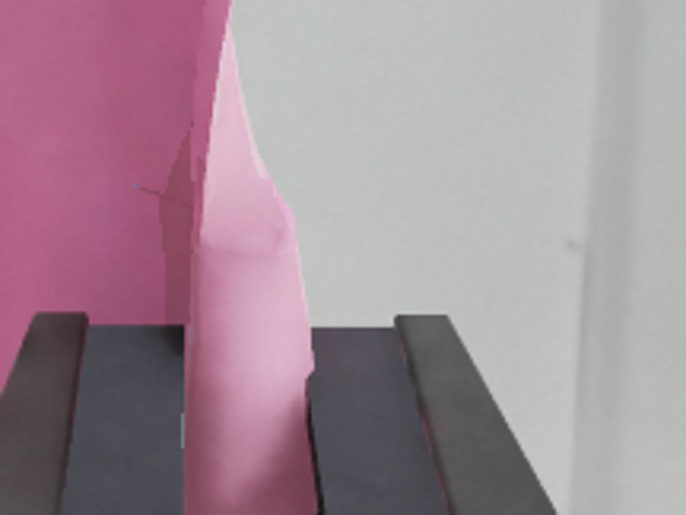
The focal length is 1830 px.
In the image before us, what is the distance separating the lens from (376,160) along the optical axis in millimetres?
573

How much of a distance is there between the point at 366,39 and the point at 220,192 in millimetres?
455

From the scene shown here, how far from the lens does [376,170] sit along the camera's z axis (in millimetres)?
572

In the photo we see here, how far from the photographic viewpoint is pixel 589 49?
58.6cm

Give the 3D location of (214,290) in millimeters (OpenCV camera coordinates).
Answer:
(-9, 2, 133)

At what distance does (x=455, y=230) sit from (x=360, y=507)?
0.454 metres

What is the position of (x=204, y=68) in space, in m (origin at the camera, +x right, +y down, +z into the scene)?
(-0.010, -0.014, 0.135)

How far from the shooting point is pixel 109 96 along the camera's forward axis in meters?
0.154

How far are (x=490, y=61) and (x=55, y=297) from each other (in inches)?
16.97

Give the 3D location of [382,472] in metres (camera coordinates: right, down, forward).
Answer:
(0.003, 0.014, 0.118)

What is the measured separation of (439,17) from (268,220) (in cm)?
46.0

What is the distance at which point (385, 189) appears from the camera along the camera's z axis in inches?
22.44

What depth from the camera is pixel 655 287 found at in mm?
559

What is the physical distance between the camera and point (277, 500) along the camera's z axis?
130 millimetres

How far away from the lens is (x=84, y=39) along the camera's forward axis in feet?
0.516

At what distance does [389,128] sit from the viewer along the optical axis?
57.7 centimetres
